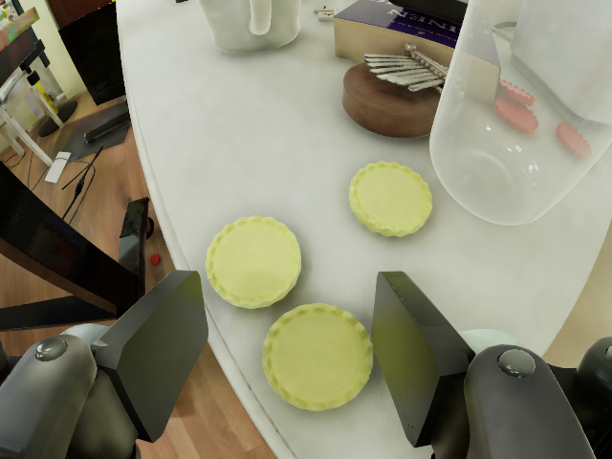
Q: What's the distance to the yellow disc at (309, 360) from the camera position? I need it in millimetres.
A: 75 millimetres
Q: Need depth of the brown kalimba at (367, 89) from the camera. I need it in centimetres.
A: 11.7 centimetres
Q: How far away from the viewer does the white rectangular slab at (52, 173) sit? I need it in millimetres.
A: 1013 millimetres
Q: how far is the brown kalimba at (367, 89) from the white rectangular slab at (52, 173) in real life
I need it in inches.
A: 62.9 inches
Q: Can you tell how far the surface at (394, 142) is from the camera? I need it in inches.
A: 4.8 inches
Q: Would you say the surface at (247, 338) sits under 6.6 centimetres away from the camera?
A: no
